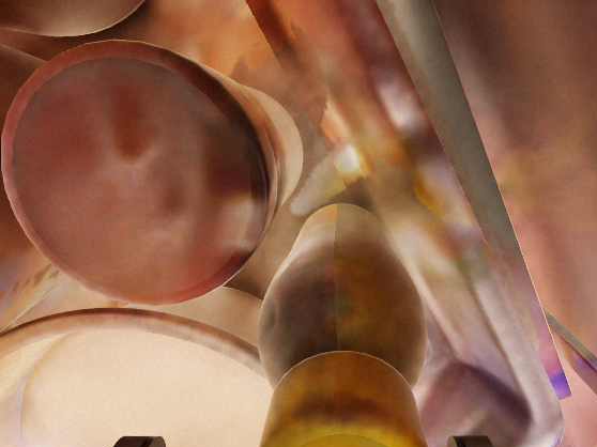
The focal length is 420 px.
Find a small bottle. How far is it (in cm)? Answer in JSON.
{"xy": [321, 428], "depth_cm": 6.8}
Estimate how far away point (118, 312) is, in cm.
13.3
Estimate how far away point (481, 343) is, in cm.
19.6
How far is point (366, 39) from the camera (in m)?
0.143
